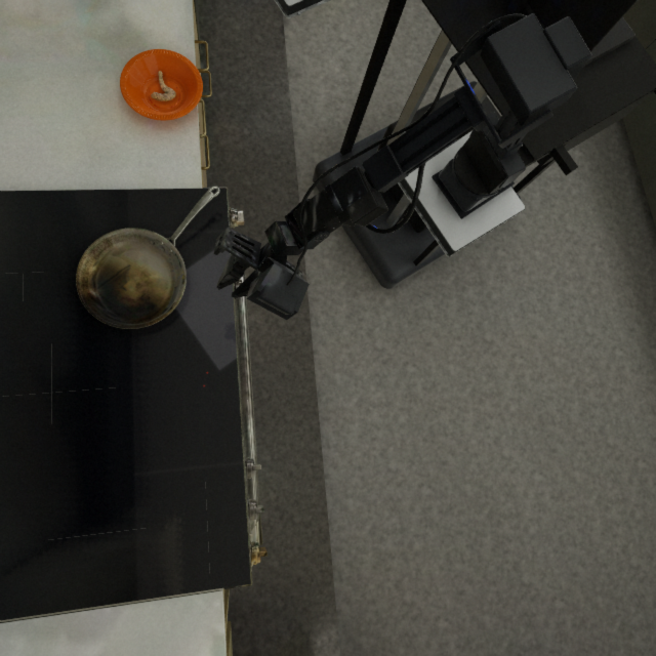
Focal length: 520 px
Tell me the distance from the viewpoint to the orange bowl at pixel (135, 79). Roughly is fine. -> 1.12 m.
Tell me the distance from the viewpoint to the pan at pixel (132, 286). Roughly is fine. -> 1.05 m.
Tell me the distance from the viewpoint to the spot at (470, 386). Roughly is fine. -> 2.05 m.
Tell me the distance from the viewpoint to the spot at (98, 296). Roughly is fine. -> 1.03 m.
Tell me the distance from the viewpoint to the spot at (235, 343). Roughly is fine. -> 1.06 m.
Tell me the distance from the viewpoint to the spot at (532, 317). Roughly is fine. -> 2.15 m.
